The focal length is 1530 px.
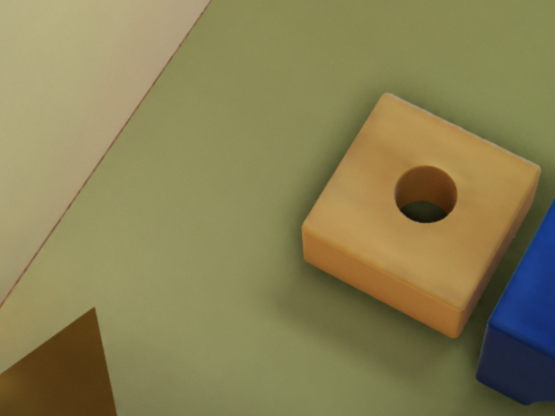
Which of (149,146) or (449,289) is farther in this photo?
(149,146)

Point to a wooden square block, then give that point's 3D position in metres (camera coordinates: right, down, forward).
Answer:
[434,275], at (0.025, 0.011, 0.248)

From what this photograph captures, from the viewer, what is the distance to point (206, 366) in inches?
10.22

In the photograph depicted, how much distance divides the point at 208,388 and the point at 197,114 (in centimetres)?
5.2

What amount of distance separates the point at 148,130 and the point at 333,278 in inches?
1.74

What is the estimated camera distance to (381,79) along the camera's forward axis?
0.280m

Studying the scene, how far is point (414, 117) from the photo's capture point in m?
0.259

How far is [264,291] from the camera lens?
264 mm

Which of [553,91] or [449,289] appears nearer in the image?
[449,289]

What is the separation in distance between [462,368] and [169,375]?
0.049m

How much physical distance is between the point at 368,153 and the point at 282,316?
1.24 inches

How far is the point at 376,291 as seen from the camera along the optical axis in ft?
0.848

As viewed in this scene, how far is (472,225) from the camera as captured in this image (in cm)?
25.1

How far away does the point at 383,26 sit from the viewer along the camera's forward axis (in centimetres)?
28.4

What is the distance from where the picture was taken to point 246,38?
284 millimetres

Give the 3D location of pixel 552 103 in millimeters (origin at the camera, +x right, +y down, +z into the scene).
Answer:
(50, -19, 276)

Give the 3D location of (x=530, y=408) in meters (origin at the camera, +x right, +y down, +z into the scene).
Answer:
(0.042, 0.033, 0.254)
